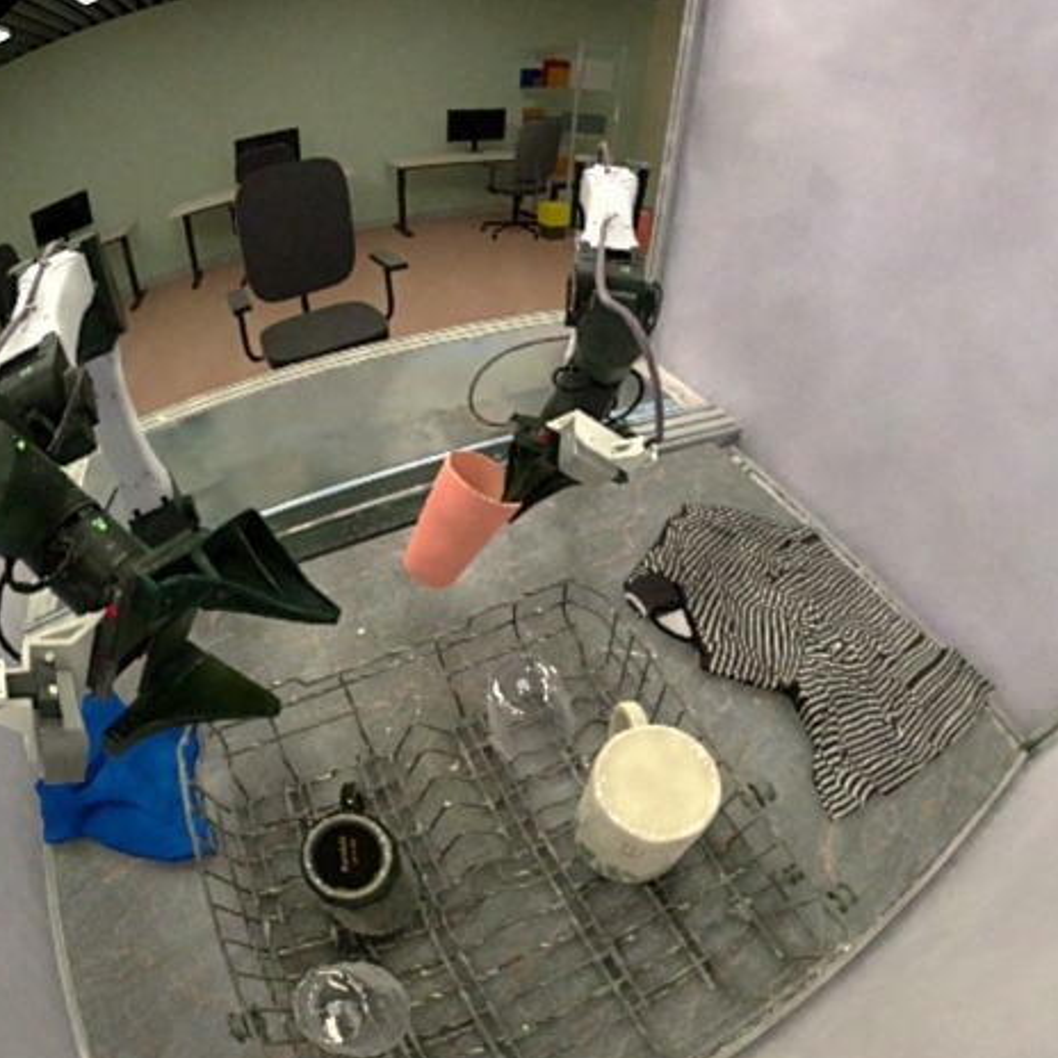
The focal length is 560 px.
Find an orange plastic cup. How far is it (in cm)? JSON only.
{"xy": [457, 500], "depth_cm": 50.7}
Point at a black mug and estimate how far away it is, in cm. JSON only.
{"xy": [377, 892], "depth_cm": 32.9}
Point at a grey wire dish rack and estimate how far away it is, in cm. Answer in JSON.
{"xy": [233, 1022], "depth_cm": 26.5}
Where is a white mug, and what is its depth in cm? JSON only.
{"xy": [671, 774], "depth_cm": 41.6}
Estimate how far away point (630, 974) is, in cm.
40.1
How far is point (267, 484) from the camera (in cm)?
76.8
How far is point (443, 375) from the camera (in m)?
1.016
